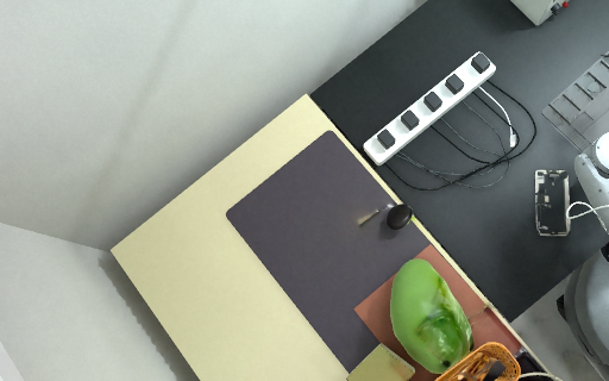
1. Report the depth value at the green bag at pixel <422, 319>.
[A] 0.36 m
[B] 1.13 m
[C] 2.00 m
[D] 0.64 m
[B] 1.13 m
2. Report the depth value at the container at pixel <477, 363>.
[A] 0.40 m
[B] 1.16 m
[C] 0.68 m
[B] 1.16 m
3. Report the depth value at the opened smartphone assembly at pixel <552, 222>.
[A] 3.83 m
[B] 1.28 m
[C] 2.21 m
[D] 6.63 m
[B] 1.28 m
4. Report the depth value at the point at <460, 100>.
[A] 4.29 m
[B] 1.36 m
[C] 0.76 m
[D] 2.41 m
[B] 1.36 m
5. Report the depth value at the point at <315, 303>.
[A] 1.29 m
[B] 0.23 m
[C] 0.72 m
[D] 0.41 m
[A] 1.29 m
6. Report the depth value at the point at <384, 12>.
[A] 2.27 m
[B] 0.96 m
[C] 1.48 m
[C] 1.48 m
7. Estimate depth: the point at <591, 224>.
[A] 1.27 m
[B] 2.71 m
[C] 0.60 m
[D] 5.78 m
[A] 1.27 m
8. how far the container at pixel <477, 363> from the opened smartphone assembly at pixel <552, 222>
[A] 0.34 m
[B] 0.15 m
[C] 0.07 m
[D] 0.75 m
[A] 0.34 m
